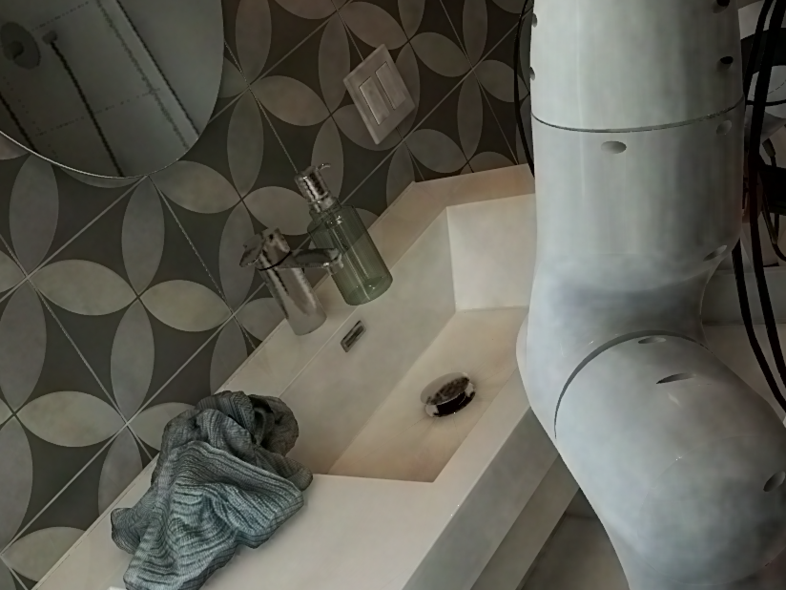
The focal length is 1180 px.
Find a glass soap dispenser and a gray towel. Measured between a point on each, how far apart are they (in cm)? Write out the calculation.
Glass soap dispenser: pixel (359, 270), depth ≈ 154.7 cm
Gray towel: pixel (168, 532), depth ≈ 120.7 cm
Difference across the image ≈ 35.8 cm
Depth difference = 154.7 - 120.7 = 34.0 cm
Total distance = √(difference across the image² + depth difference²) = √(35.8² + 34.0²) = 49.4 cm
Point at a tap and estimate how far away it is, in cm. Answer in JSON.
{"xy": [305, 302], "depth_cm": 156.3}
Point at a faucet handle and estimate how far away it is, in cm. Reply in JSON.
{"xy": [263, 249], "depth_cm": 152.5}
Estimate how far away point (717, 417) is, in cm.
61.2
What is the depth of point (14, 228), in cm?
137.9
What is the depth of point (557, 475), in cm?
125.1
